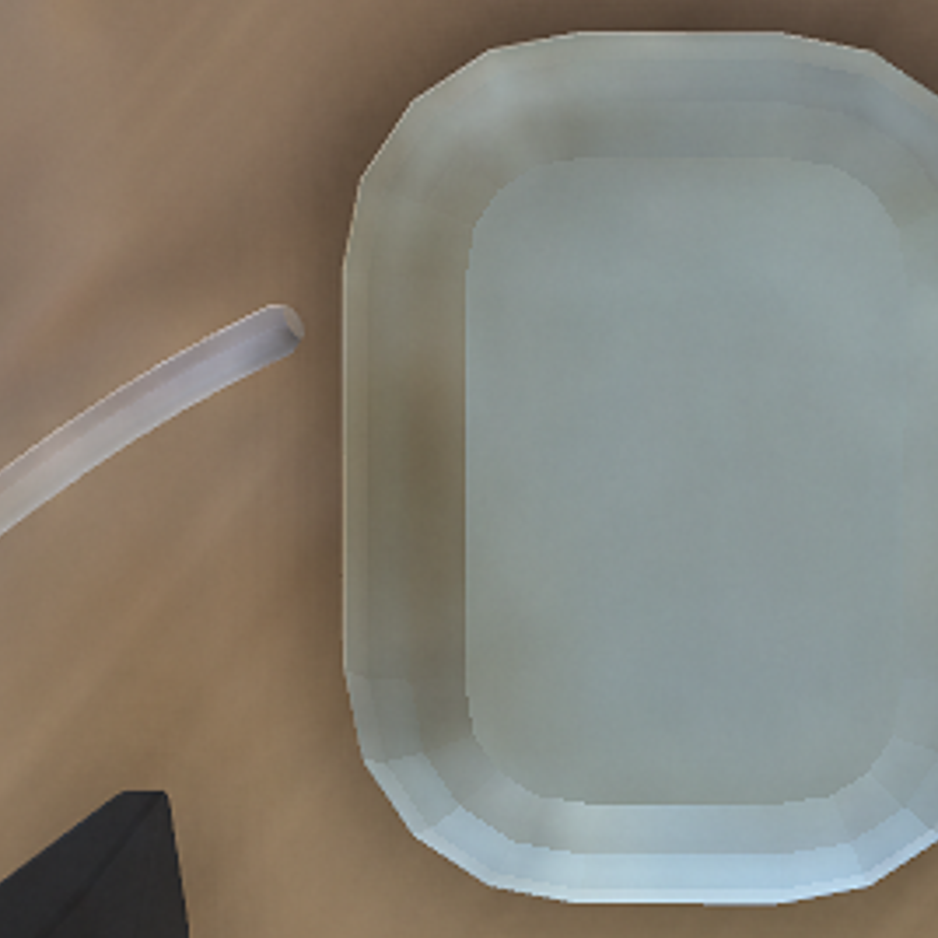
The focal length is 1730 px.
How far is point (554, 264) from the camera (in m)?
0.11
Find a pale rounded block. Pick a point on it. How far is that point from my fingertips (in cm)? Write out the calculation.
Where the fingertips would meet: at (636, 857), depth ≈ 11.5 cm
Pale rounded block: at (554, 316), depth ≈ 10.7 cm
Forward = object depth - fingertip depth = 10.7 - 11.5 = -0.8 cm
Right of the fingertips ≈ -0.5 cm
Down from the fingertips ≈ -3.6 cm
Total distance = √(forward² + right² + down²) = √((-0.8)² + (-0.5)² + (-3.6)²) = 3.7 cm
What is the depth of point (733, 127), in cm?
10.7
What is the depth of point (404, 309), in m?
0.11
